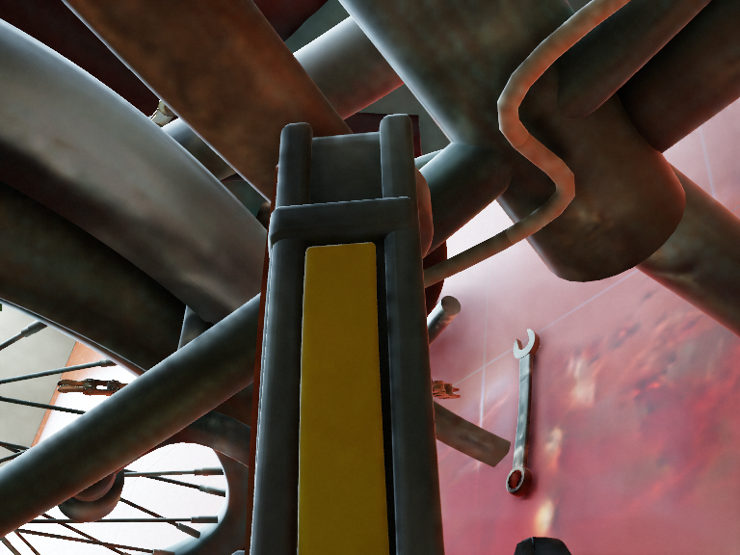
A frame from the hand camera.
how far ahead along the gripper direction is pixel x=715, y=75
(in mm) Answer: 111 mm.
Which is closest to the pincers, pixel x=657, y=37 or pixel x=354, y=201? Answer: Pixel x=354, y=201.
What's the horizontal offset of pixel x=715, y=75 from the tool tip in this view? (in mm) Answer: 69 mm right.
